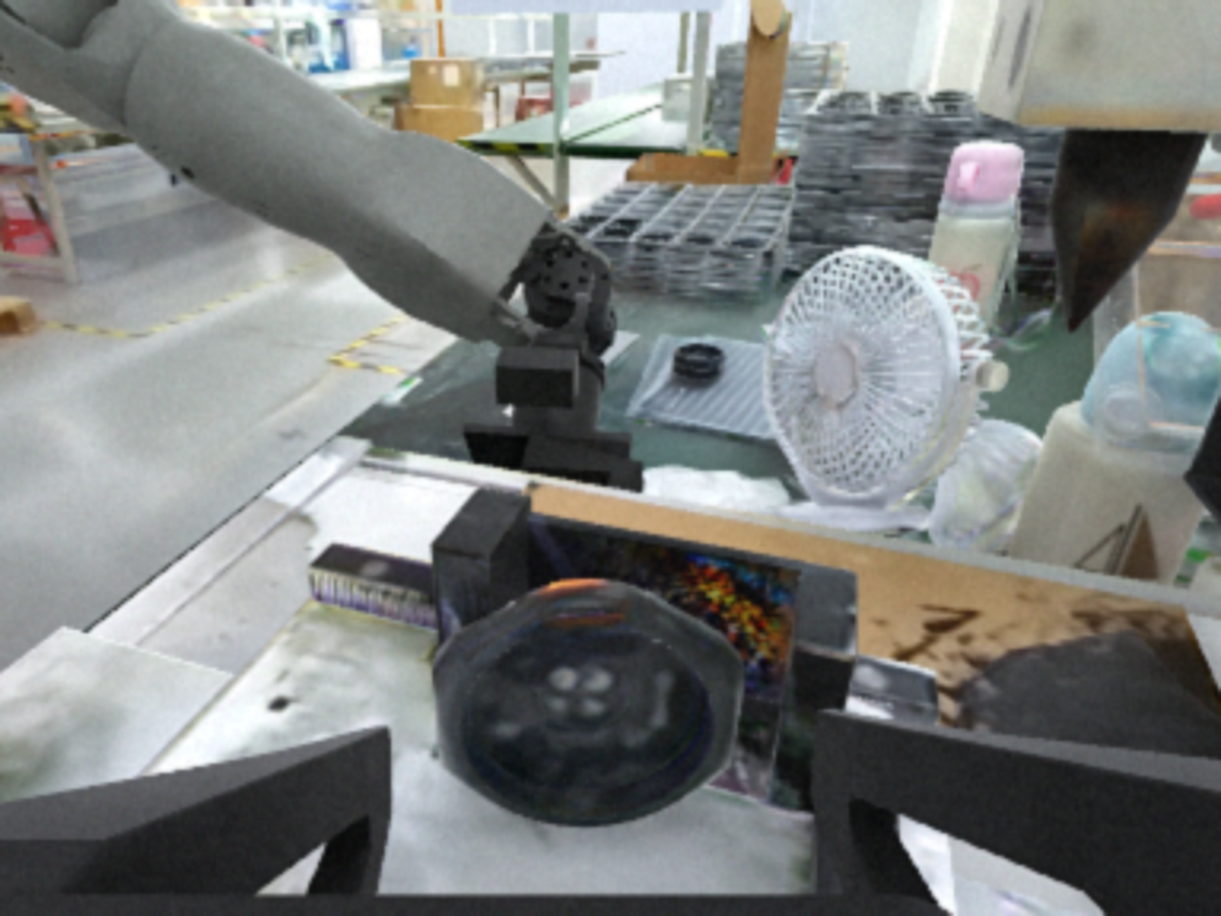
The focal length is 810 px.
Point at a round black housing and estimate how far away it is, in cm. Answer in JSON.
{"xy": [615, 701], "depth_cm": 14.6}
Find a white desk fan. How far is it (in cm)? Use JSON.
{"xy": [863, 338], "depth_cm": 47.9}
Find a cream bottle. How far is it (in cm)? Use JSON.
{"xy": [974, 195], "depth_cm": 78.2}
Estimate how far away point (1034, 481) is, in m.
0.476
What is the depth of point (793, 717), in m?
0.144
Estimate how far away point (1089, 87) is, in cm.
13.9
